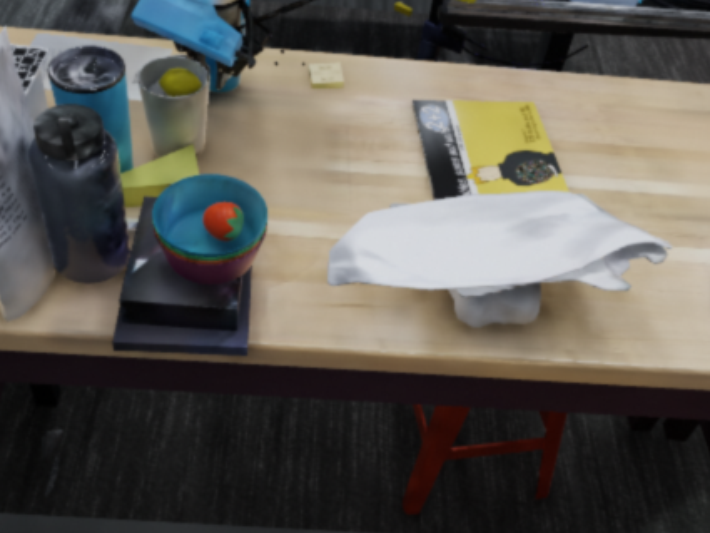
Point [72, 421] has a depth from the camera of 1982 mm.
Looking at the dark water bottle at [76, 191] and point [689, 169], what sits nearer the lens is the dark water bottle at [76, 191].
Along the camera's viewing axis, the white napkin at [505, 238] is 931 mm out.
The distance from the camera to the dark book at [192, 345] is 907 mm.
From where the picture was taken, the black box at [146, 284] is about 905 mm away.
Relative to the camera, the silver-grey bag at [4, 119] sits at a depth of 826 mm.
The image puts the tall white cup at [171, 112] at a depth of 1047 mm.
